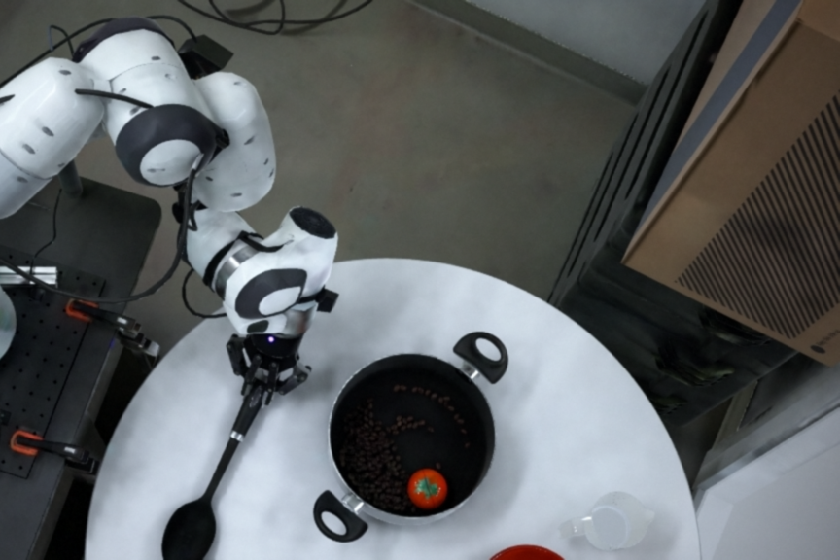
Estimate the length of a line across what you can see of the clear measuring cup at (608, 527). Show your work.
Real span ≈ 7.3 cm
Edges: (594, 506), (622, 548)
Span in the image = √((622 − 594)² + (548 − 506)²) = 50 px
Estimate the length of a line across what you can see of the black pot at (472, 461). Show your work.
Real span ≈ 25.0 cm
Edges: (328, 422), (494, 451)
Span in the image = √((494 − 328)² + (451 − 422)²) = 169 px
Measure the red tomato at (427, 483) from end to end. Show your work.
Real span ≈ 5.9 cm
Edges: (427, 468), (427, 509)
Span in the image = 509 − 468 = 41 px
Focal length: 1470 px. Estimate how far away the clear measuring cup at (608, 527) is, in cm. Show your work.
Depth = focal length × real span ÷ span in the image = 1470 × 7.3 ÷ 50 = 214.6 cm
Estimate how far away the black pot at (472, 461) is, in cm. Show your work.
Depth = focal length × real span ÷ span in the image = 1470 × 25.0 ÷ 169 = 217.5 cm
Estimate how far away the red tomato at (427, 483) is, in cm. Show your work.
Depth = focal length × real span ÷ span in the image = 1470 × 5.9 ÷ 41 = 211.5 cm
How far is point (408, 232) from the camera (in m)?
3.104
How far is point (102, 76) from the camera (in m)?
1.612
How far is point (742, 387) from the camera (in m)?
2.568
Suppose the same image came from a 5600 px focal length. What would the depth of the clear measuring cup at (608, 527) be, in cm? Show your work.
Depth = focal length × real span ÷ span in the image = 5600 × 7.3 ÷ 50 = 817.6 cm
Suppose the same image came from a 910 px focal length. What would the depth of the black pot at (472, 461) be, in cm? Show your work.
Depth = focal length × real span ÷ span in the image = 910 × 25.0 ÷ 169 = 134.6 cm
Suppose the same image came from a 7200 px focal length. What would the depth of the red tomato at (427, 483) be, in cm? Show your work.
Depth = focal length × real span ÷ span in the image = 7200 × 5.9 ÷ 41 = 1036.1 cm
